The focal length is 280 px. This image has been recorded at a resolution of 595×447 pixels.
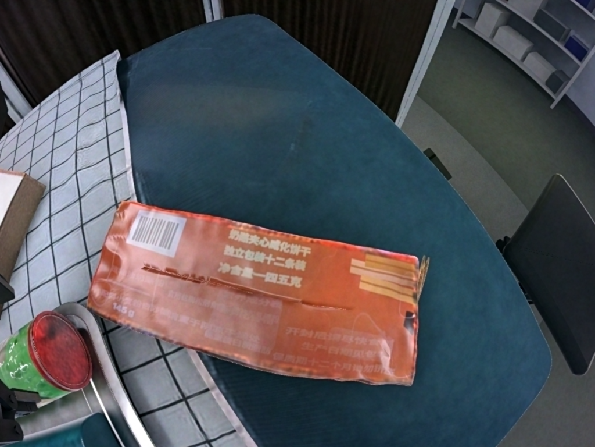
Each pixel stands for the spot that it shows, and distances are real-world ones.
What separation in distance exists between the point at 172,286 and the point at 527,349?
12.43 inches

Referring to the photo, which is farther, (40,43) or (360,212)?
(40,43)

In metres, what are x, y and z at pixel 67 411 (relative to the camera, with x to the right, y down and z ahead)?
(-0.207, 0.169, 0.150)

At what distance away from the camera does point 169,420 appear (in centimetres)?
16.4

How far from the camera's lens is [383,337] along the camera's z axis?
0.150 metres

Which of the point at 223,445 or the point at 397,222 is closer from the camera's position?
the point at 223,445

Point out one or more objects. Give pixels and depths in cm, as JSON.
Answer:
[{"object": "orange snack package", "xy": [222, 300], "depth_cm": 15.6}]

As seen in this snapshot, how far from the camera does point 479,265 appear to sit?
0.744 ft

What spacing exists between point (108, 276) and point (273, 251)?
11.6 centimetres

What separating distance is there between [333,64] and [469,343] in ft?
2.678

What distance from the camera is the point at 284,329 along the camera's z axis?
0.150 meters

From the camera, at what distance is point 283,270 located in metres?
0.164

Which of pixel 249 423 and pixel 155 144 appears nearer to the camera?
pixel 249 423

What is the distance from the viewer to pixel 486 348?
19.4cm

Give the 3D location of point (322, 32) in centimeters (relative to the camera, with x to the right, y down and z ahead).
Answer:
(7.0, -52.8, 65.3)

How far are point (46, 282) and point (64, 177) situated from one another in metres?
0.129

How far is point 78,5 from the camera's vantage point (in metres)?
0.287

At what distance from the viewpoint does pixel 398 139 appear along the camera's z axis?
286mm
